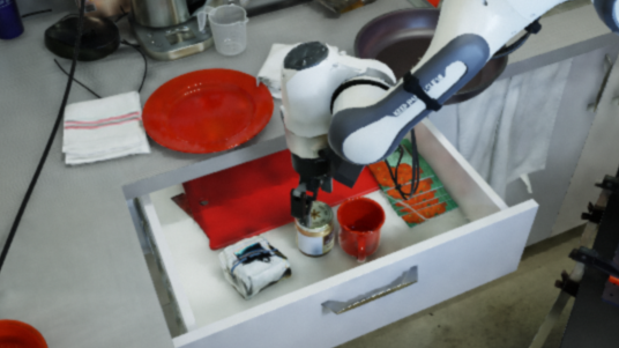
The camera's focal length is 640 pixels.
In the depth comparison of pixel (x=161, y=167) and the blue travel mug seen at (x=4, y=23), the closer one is pixel (x=161, y=167).
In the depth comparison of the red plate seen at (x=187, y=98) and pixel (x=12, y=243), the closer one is pixel (x=12, y=243).
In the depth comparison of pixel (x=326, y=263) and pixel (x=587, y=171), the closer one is pixel (x=326, y=263).
